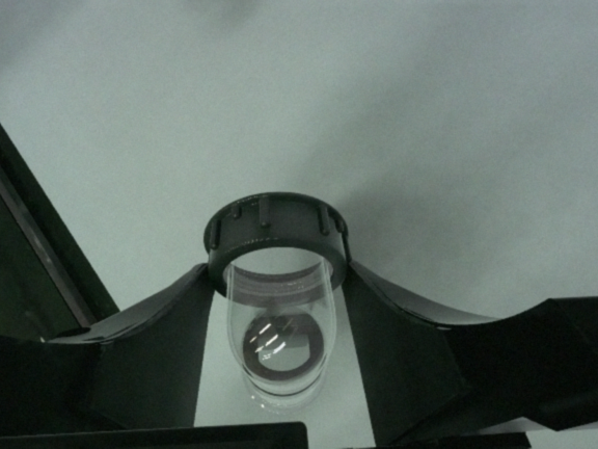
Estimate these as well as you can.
depth reading for the spot at (x=528, y=33) = 22 centimeters
depth reading for the spot at (x=396, y=423) = 9 centimeters
depth reading for the spot at (x=350, y=70) = 25 centimeters
depth reading for the spot at (x=406, y=36) = 24 centimeters
depth reading for the spot at (x=211, y=5) = 27 centimeters
depth reading for the spot at (x=364, y=410) = 25 centimeters
depth reading for the spot at (x=322, y=143) = 25 centimeters
